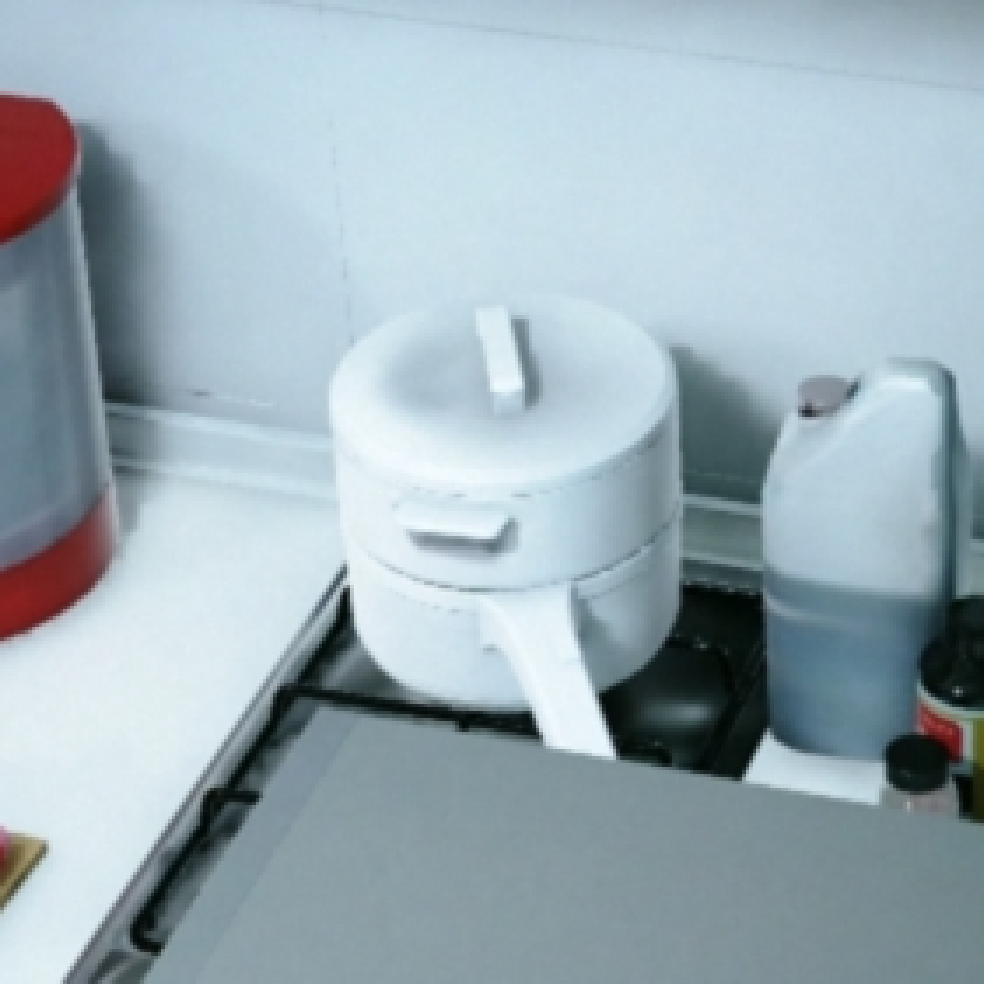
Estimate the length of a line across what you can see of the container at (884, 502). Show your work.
Real size: about 11.3 cm
Opposite edges: (763, 560), (969, 560)
Apparent size = 969 - 763 = 206 px
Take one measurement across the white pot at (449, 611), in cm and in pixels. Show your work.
Real size: about 18.3 cm
Opposite edges: (354, 607), (678, 574)
Apparent size = sqrt((678 - 354)^2 + (607 - 574)^2) = 326 px
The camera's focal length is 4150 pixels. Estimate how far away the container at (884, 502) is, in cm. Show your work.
Depth = focal length * real size / apparent size = 4150 * 11.3 / 206 = 227.6 cm
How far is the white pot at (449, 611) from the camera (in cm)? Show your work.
Depth = focal length * real size / apparent size = 4150 * 18.3 / 326 = 233.0 cm
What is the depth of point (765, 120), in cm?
235.7
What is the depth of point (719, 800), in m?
1.804
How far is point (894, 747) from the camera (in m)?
2.203
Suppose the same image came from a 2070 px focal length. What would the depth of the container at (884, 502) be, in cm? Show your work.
Depth = focal length * real size / apparent size = 2070 * 11.3 / 206 = 113.5 cm
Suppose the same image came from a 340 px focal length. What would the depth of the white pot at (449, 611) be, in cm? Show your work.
Depth = focal length * real size / apparent size = 340 * 18.3 / 326 = 19.1 cm
